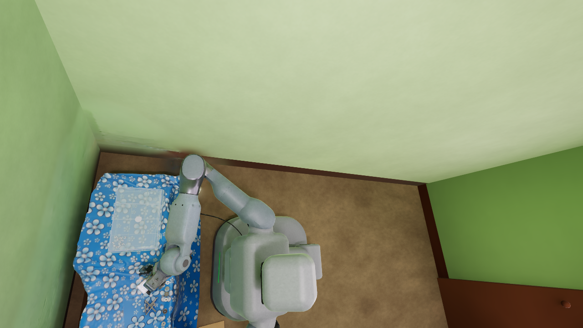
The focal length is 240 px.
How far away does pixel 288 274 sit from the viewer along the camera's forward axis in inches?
26.04

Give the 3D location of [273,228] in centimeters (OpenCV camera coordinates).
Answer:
(-11.5, 41.4, 152.4)

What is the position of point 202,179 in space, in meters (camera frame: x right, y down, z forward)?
(-0.349, 0.062, 0.931)

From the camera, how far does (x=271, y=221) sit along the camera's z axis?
3.171 ft

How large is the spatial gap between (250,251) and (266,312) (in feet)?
0.71

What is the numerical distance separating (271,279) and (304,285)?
0.308 ft

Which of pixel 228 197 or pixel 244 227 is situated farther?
pixel 244 227

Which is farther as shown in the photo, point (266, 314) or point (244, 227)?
point (244, 227)

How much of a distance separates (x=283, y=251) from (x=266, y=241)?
81 millimetres

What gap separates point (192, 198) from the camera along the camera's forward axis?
2.970 ft

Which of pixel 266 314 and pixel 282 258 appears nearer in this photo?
pixel 282 258

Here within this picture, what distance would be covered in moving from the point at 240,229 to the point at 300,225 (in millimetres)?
435

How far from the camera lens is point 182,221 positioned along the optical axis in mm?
866

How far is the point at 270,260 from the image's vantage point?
0.69 meters

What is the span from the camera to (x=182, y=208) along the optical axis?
0.88 m

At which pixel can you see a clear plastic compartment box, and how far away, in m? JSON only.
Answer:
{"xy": [138, 214], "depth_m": 1.124}

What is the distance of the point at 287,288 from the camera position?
65.1 centimetres

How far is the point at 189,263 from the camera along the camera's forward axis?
878mm
